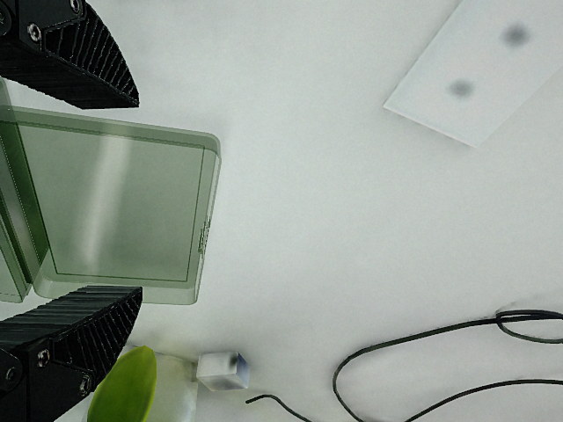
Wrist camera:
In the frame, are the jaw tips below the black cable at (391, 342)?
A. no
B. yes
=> A. no
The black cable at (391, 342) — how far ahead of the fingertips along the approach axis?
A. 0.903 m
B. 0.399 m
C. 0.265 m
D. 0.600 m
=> C. 0.265 m
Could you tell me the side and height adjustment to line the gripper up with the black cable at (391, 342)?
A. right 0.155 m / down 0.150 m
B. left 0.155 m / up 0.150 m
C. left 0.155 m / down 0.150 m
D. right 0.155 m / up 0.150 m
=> A. right 0.155 m / down 0.150 m
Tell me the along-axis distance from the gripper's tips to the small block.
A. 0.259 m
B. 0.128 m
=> A. 0.259 m
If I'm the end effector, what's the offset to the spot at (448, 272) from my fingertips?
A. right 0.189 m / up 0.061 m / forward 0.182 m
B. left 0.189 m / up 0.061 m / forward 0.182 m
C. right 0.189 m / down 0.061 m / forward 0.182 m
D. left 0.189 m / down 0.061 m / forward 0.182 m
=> C. right 0.189 m / down 0.061 m / forward 0.182 m
